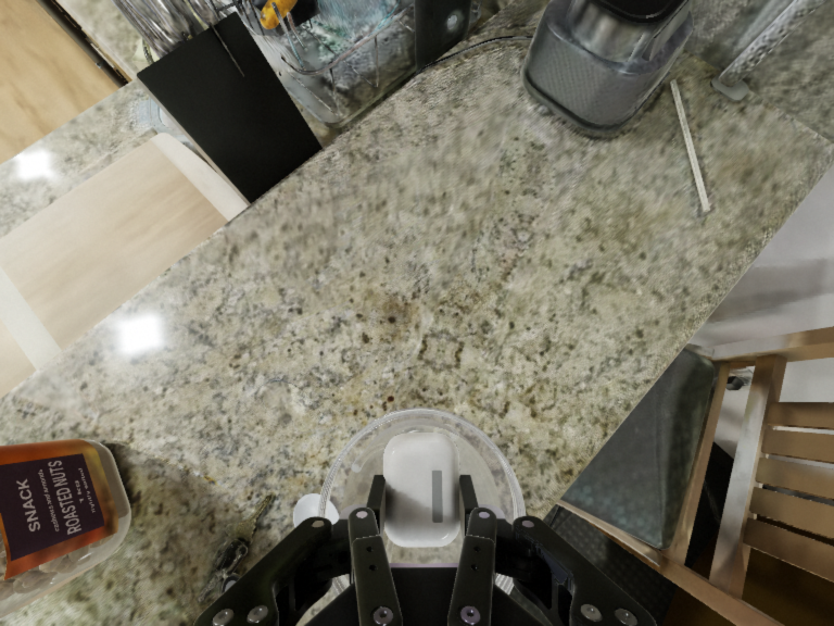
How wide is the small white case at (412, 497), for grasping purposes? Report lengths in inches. 1.6
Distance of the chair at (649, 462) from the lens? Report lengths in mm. 665
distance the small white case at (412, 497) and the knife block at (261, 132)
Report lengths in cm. 46.3
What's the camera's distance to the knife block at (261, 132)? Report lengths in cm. 43.8
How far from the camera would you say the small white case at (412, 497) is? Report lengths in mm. 185
